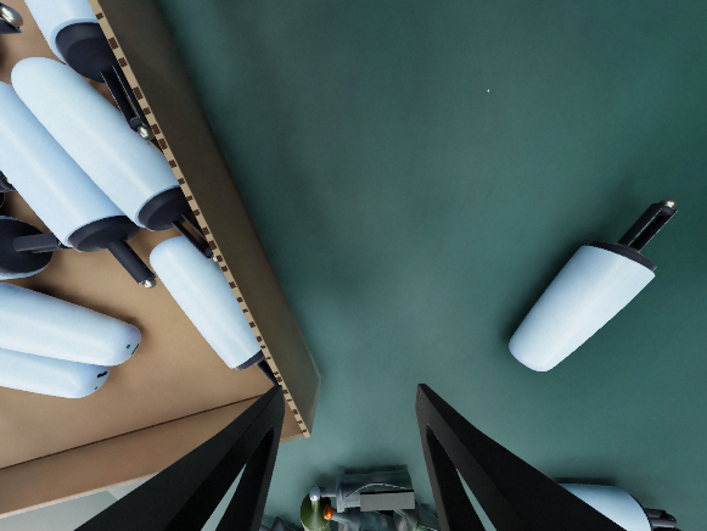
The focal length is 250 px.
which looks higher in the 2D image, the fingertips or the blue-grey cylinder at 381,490 the fingertips
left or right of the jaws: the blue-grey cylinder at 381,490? right
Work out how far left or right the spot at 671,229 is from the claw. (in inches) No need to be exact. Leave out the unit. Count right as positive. 9
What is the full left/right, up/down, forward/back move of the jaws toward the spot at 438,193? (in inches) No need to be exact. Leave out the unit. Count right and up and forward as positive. 2, 3, 4
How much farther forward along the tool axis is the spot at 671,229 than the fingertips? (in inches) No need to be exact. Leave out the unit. 4
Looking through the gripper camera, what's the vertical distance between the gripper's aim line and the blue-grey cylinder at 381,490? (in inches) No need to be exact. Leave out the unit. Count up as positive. -7
